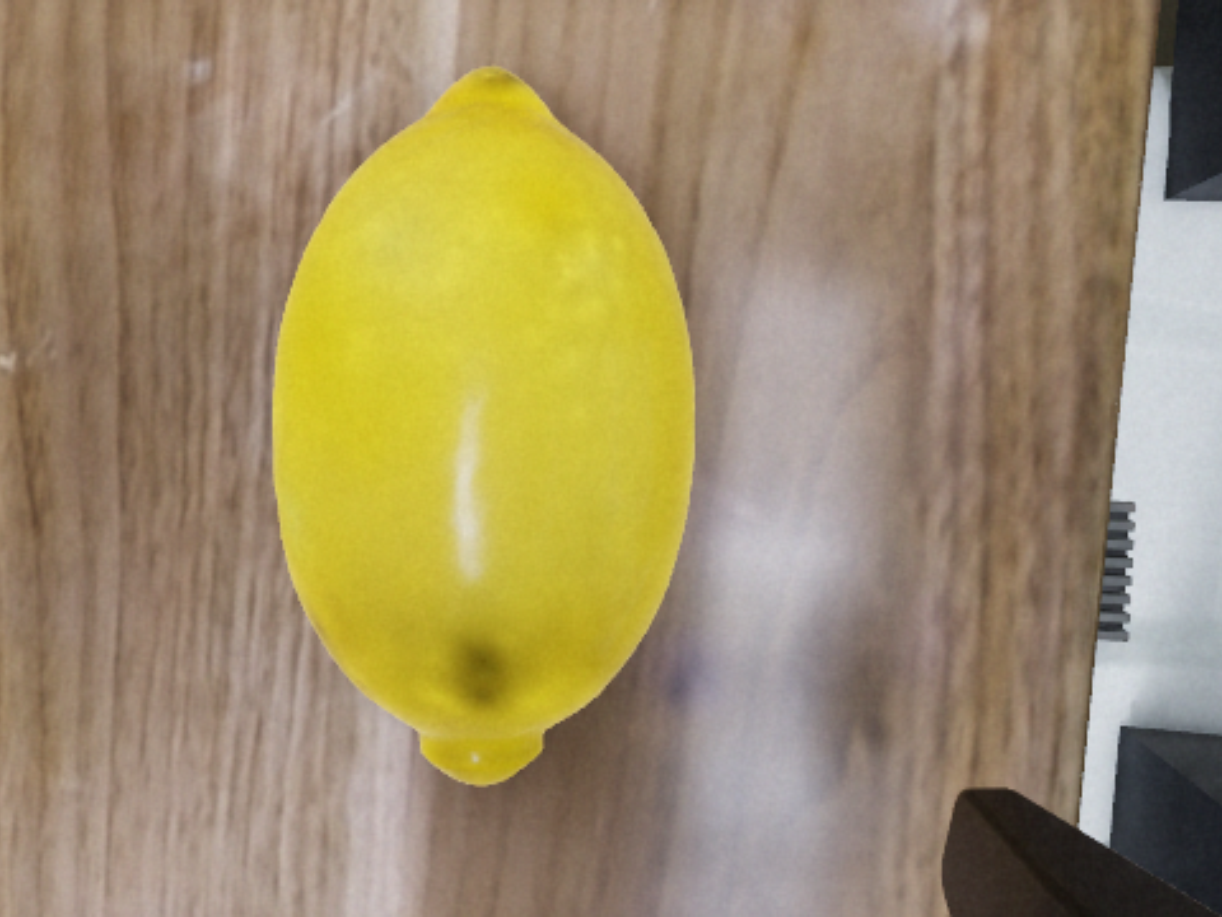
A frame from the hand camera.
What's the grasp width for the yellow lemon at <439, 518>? 6.4cm or so.
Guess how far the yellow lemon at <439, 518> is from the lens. It's about 11.6cm away.
